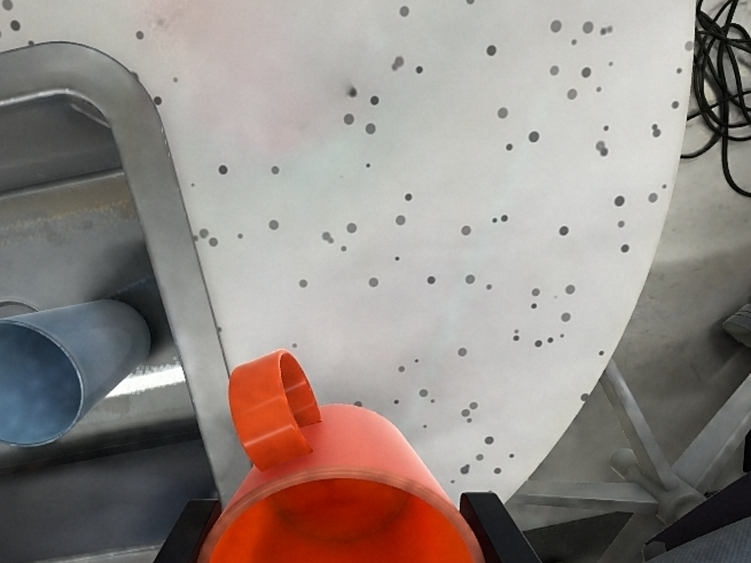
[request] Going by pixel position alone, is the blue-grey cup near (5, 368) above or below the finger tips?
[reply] above
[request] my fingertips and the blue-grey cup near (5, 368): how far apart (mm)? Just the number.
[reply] 155
